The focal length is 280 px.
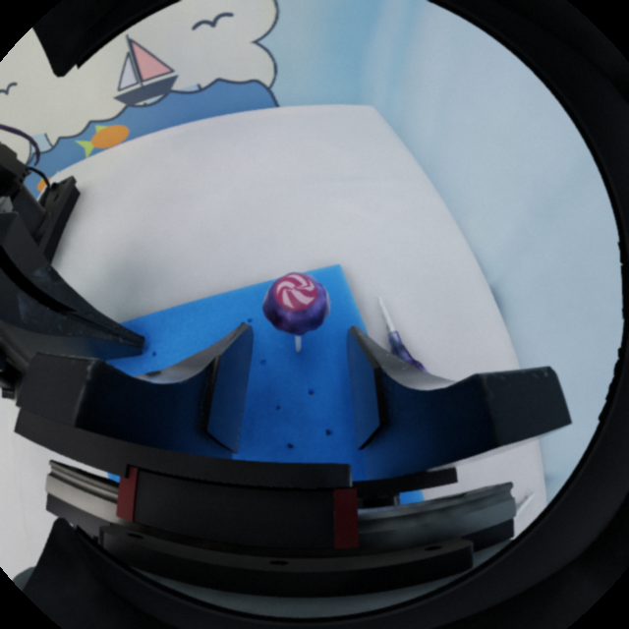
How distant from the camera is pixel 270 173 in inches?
10.24

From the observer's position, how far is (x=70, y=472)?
0.093 ft

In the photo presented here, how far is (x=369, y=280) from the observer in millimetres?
204

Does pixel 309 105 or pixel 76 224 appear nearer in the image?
pixel 76 224

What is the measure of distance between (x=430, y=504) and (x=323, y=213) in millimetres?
234

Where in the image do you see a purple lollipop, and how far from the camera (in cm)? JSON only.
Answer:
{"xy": [296, 294], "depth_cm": 10.8}

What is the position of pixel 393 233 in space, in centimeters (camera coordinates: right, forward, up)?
(6.8, 22.6, 7.0)

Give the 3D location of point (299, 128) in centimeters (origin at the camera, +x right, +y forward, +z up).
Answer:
(-2.0, 30.8, 24.4)

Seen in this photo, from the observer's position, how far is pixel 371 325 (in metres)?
0.188

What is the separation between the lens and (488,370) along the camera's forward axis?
17.4 centimetres

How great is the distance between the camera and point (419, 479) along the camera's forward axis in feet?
0.228

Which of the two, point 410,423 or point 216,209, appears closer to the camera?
point 410,423

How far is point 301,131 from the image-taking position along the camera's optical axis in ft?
0.996

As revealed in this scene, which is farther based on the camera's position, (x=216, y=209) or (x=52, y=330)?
(x=216, y=209)

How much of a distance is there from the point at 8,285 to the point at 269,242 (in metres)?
0.185

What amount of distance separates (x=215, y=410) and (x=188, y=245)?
0.176 metres

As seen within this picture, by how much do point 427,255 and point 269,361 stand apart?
0.153 metres

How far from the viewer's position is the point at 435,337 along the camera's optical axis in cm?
18.5
